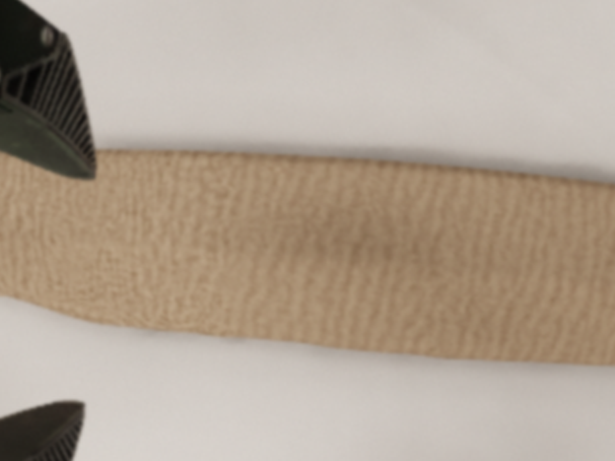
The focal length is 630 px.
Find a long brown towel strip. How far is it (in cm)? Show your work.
Pixel: (553, 271)
Edge pixels: (449, 359), (466, 166)
Apparent size = √((466 - 449)² + (359 - 166)²) = 194 px
True size ≈ 8.9 cm
Depth = focal length · true size / apparent size = 630 · 8.9 / 194 = 28.9 cm
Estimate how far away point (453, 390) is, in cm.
31.4
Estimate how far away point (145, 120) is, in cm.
28.9
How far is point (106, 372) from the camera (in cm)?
33.3
